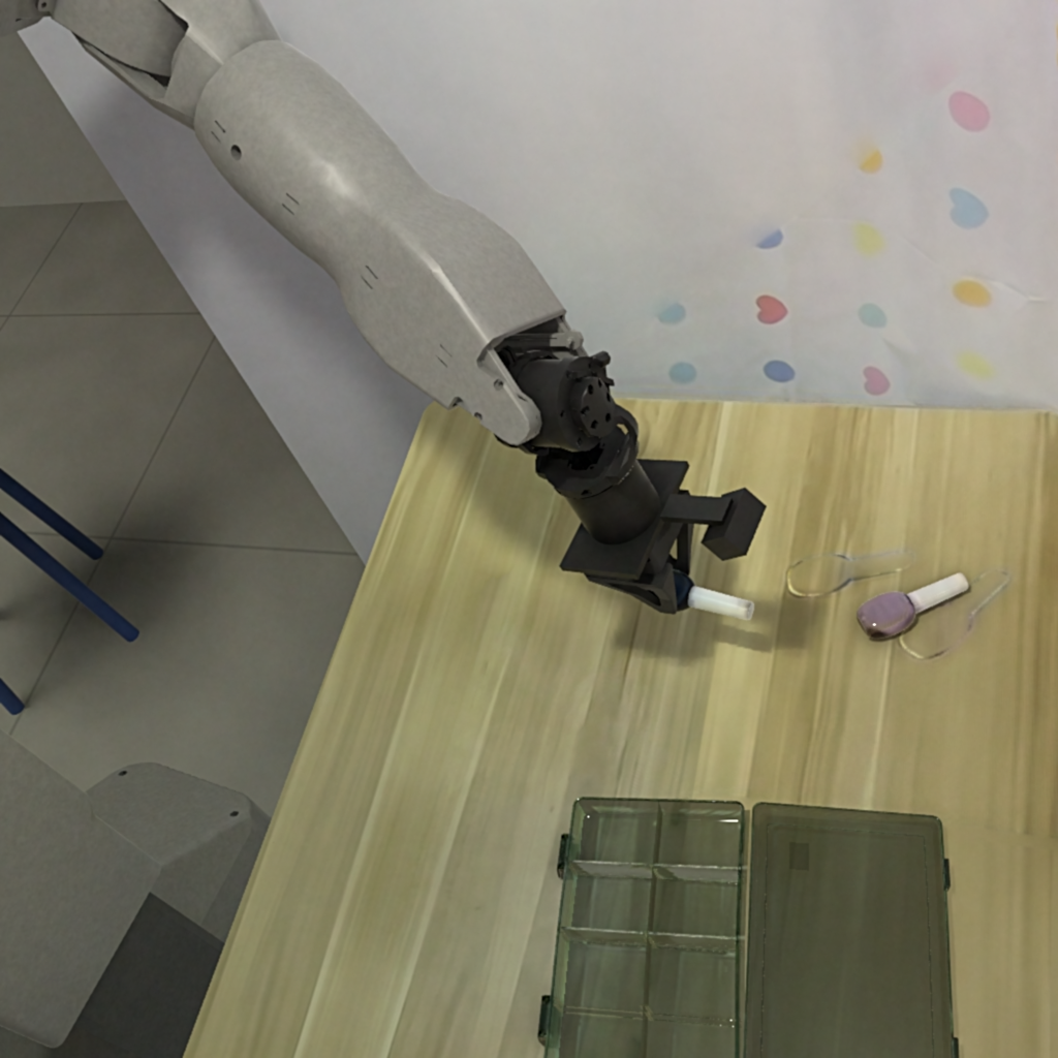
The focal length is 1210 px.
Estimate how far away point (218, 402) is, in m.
2.47
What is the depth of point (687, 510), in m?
0.83
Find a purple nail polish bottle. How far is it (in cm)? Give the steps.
Pixel: (892, 613)
Edge pixels: (860, 627), (912, 602)
Size in the image = sqrt((912 - 860)^2 + (627 - 602)^2) = 58 px
Real size ≈ 4.4 cm
Depth = focal length * real size / size in the image = 1210 * 4.4 / 58 = 91.8 cm
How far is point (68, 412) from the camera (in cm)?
257.2
